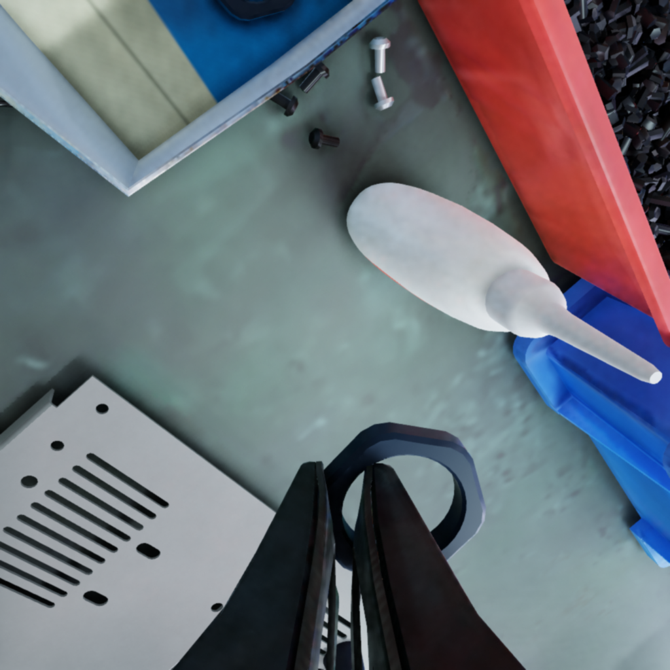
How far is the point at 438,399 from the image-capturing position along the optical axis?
0.728 feet

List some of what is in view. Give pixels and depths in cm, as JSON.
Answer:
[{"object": "lock nut", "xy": [390, 440], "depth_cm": 8.3}, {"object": "grey metal panel", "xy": [206, 522], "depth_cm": 19.9}, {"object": "white glue bottle", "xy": [453, 239], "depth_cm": 13.0}]

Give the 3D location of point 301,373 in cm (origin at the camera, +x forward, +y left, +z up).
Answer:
(19.7, 1.2, -1.4)

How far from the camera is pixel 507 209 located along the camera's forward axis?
0.20m

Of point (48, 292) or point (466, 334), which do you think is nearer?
point (48, 292)

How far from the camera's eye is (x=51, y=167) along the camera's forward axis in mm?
147

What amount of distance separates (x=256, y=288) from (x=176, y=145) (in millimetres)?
65

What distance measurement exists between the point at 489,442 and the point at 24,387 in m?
0.18

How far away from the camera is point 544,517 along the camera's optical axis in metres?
0.28

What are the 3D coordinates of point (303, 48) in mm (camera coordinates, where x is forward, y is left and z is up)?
(132, 8, 69)

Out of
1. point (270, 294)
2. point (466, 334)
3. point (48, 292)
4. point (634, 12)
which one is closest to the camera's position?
point (634, 12)

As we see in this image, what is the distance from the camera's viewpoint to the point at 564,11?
110 mm

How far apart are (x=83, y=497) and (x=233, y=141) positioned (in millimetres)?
123

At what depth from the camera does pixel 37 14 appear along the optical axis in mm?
130

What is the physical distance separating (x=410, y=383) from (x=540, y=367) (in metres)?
0.05

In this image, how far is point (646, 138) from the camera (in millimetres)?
151

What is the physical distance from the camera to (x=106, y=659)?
0.21 metres

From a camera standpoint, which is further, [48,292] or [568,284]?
[568,284]
